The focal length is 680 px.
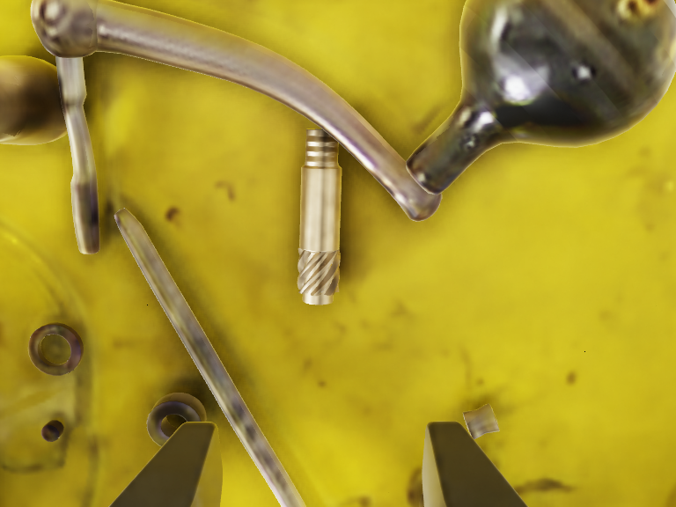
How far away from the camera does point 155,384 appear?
0.468ft

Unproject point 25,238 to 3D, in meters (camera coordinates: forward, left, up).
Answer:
(0.137, 0.063, 0.003)

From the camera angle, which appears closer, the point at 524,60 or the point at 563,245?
the point at 524,60

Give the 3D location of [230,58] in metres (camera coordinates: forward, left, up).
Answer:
(0.116, 0.018, 0.033)

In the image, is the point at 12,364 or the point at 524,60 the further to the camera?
the point at 12,364

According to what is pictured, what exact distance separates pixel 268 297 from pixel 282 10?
56 mm

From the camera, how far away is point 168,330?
0.140 m

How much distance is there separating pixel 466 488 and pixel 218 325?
0.079 meters

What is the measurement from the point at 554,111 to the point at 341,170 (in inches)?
1.78

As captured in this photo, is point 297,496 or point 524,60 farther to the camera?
point 297,496

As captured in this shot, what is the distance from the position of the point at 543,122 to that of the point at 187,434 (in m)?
0.068

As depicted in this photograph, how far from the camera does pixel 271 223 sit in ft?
0.444

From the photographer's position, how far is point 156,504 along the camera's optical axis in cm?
6.9

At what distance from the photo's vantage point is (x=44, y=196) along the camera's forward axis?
0.135 meters

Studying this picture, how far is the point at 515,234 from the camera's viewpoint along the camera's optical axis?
0.135m

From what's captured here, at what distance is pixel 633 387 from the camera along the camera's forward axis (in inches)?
5.54

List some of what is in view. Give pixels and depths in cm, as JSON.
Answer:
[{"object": "dark metal ring", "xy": [163, 407], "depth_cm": 13.7}, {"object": "reel handle", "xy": [591, 80], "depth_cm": 9.6}, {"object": "roller", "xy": [484, 419], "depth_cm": 13.6}, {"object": "washer", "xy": [63, 328], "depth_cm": 13.7}, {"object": "metal cylindrical shaft", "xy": [326, 192], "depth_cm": 12.5}]

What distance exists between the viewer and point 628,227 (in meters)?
0.134
